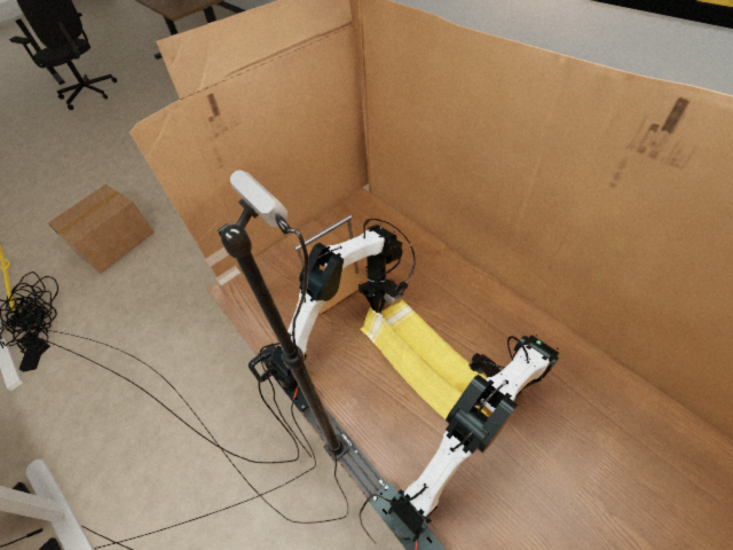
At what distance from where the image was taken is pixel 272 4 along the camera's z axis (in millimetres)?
1135

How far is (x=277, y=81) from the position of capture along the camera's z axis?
1274mm

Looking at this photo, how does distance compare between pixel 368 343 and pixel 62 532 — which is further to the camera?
pixel 62 532

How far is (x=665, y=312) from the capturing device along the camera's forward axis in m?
1.05

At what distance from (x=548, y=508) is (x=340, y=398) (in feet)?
1.95

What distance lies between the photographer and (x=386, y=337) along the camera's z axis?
51.55 inches

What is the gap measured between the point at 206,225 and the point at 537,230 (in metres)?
1.05

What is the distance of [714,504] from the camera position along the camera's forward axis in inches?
40.19

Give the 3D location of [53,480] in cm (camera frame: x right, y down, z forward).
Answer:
(-146.5, 96.1, 181.9)

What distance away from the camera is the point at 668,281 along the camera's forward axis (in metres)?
1.00

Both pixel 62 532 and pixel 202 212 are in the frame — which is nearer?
pixel 202 212

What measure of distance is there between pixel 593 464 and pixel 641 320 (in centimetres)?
39.0

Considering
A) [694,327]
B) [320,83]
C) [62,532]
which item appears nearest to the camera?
[694,327]

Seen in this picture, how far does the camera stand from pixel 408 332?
1.36 meters

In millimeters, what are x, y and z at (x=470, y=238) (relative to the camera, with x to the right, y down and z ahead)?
(357, -126, 1462)

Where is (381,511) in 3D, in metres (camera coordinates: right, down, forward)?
(0.035, 0.585, 1.020)

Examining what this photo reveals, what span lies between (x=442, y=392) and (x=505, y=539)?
14.42 inches

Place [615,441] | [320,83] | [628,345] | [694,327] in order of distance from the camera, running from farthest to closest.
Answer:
[320,83], [628,345], [615,441], [694,327]

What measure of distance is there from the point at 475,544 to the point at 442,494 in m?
0.12

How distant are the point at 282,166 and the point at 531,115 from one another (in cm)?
83.1

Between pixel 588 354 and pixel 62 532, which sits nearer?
pixel 588 354

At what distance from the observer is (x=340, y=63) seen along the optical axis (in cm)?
140.2

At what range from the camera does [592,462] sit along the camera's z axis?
109.2 cm
